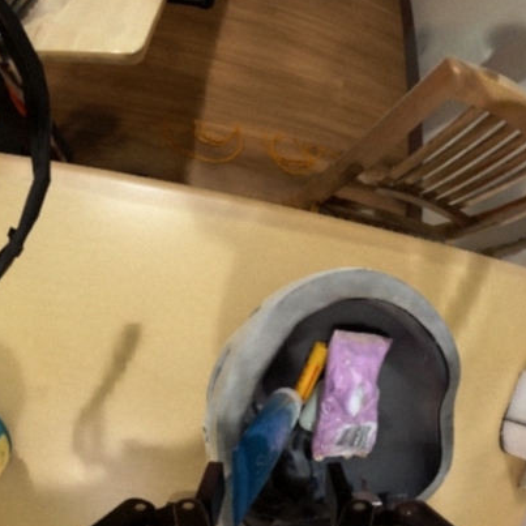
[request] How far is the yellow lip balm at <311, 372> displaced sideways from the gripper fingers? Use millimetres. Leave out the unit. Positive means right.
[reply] +30
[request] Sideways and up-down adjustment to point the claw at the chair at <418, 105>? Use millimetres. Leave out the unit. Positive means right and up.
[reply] +189, +332
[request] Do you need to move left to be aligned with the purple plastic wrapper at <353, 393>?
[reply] nope
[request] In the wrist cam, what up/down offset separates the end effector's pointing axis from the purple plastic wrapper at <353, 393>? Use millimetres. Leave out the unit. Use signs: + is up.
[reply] +15
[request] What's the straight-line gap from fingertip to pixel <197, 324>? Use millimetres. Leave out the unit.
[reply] 173
